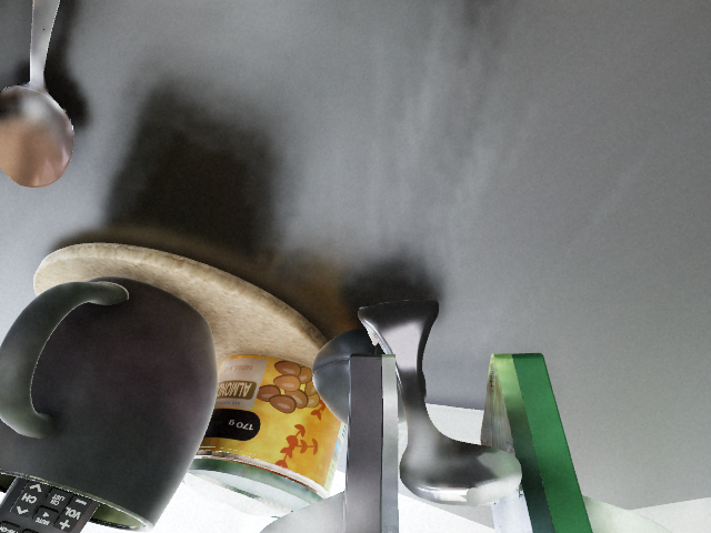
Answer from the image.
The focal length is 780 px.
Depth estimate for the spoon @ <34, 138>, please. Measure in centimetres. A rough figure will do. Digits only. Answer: 32
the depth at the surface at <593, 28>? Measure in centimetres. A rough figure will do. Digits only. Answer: 21
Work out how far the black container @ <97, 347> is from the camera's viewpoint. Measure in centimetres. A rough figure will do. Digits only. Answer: 36
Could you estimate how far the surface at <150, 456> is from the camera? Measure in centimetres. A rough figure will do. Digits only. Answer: 36
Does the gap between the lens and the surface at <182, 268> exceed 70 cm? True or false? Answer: false
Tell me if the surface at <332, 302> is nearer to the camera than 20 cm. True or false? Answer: false
